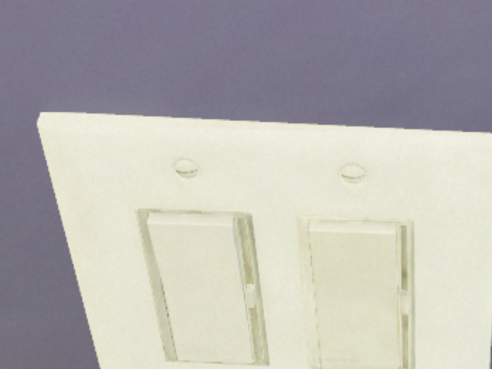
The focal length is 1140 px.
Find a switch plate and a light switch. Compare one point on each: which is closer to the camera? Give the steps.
Switch plate: pixel (219, 166), depth ≈ 31.2 cm
Light switch: pixel (360, 332), depth ≈ 34.7 cm
Compare the depths: 31.2 < 34.7
Closer: switch plate
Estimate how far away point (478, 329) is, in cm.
34.4
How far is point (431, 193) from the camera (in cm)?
31.1
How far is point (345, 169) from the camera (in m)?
0.309
